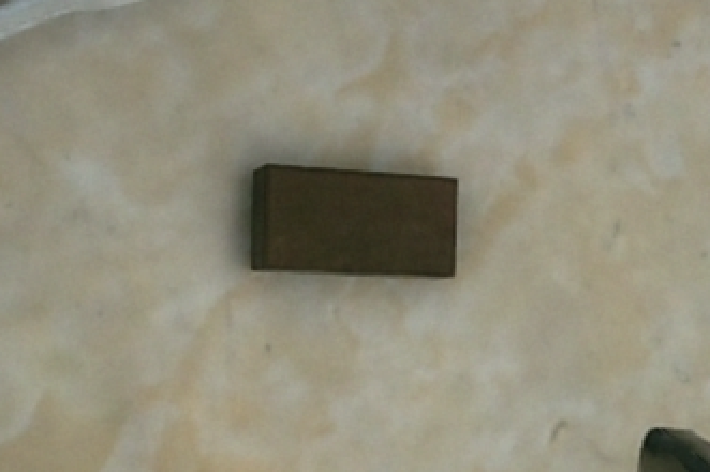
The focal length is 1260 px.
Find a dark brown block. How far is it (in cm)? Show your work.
Position in the image: (367, 243)
Edges: (251, 217), (456, 226)
Span in pixels = √((456 − 251)² + (226 − 217)²) = 205 px
Physical span ≈ 6.1 cm
Depth = focal length × physical span ÷ span in pixels = 1260 × 6.1 ÷ 205 = 37.5 cm
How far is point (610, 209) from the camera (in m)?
0.409
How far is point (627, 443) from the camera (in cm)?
41.1
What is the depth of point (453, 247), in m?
0.376
